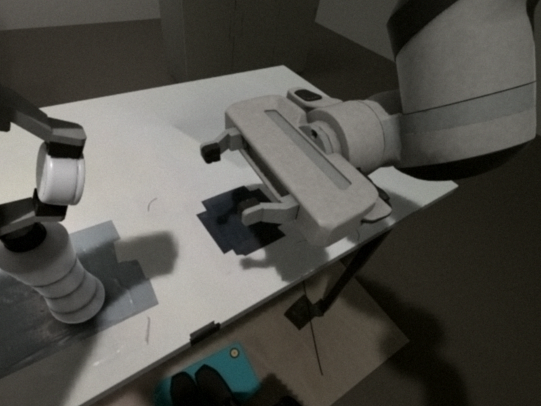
Is the camera closer to the surface at [323, 200] than to the surface at [408, 351]?
Yes.
Work out how far the white bottle at [53, 249] is from the camera's viewpoint. Roughly is fine. Reply in plain English.
I'd say 27 cm.
In this picture, how far from the camera is the surface at [484, 367]? Roughly is fine. Reply in plain English.
Roughly 119 cm.
Do you think the surface at [495, 164] or the surface at [399, 255] is closer to the camera? Reply in plain English.
The surface at [495, 164], it seems.
camera distance: the surface at [523, 366] less than the surface at [374, 398]?
No.
